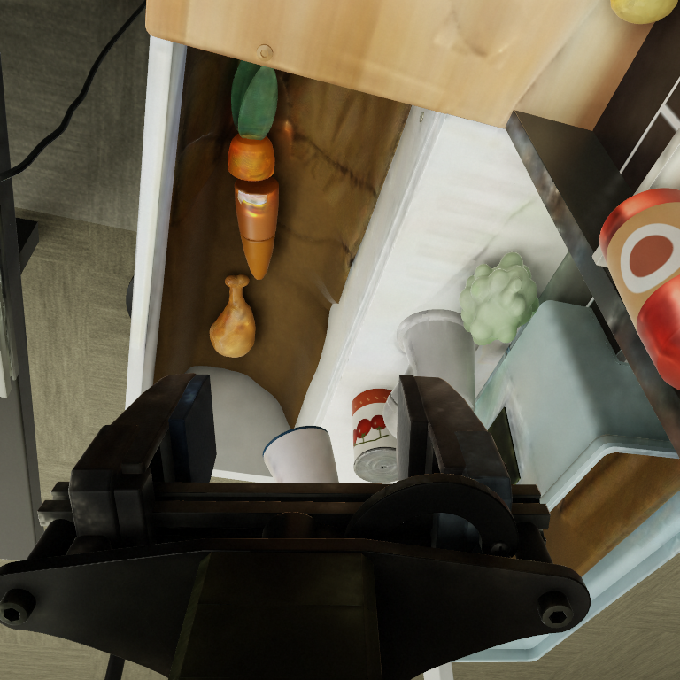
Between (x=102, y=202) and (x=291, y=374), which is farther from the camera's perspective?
(x=102, y=202)

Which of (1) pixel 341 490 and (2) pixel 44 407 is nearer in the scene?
(1) pixel 341 490

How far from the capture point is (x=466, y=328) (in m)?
0.424

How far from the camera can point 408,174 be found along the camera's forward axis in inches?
15.33

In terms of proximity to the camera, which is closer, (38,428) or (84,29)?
(84,29)

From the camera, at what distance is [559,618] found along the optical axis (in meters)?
0.107

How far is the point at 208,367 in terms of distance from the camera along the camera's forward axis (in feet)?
2.211

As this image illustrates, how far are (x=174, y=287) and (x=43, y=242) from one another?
661 millimetres

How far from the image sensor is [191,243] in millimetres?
517

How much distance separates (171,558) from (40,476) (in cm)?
163.2

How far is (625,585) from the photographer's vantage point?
15.20 inches

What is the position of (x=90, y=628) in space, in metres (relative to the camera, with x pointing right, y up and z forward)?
(-0.043, -0.050, 0.111)

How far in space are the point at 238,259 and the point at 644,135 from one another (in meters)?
0.362

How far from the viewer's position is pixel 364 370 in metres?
0.480

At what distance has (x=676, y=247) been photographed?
0.646ft

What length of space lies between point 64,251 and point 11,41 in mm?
345

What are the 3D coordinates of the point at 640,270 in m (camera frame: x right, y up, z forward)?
(0.096, 0.022, 0.203)
